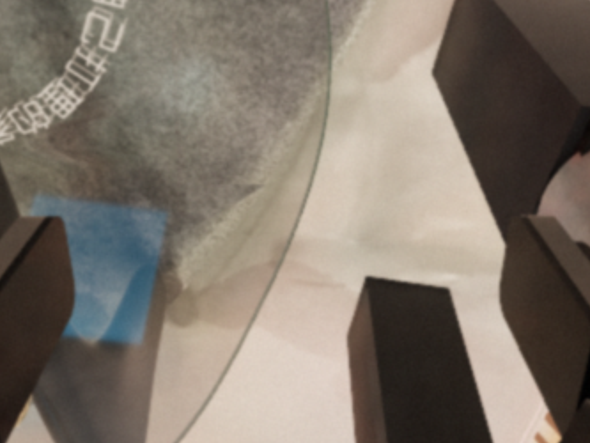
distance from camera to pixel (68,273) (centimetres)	13
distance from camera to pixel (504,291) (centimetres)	13
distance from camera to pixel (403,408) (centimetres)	85
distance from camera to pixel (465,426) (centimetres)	85
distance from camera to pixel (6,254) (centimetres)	11
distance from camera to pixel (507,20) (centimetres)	61
